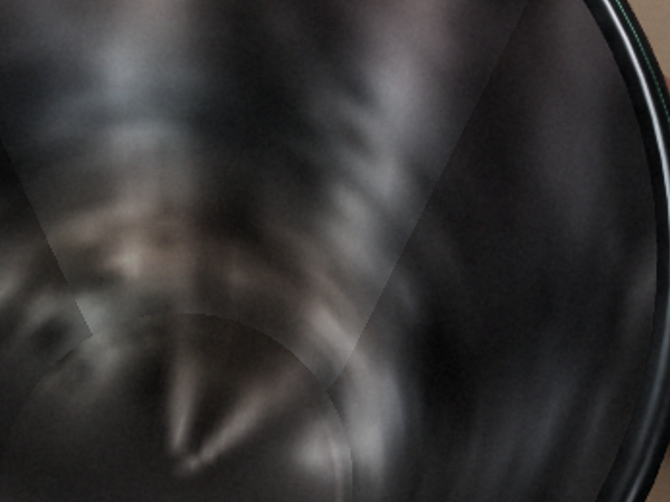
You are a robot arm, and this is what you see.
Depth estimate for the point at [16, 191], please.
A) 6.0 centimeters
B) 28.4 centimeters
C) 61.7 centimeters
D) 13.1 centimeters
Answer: D) 13.1 centimeters
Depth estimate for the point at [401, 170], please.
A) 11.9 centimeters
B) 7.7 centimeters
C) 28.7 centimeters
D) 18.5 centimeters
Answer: A) 11.9 centimeters
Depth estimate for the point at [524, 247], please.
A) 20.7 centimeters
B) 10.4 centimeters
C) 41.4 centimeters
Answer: B) 10.4 centimeters
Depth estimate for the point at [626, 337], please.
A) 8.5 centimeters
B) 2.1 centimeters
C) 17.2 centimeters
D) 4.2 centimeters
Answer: A) 8.5 centimeters
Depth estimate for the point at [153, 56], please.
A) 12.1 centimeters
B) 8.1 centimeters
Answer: A) 12.1 centimeters
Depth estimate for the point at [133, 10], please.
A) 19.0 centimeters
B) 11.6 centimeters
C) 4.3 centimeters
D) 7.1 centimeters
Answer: B) 11.6 centimeters
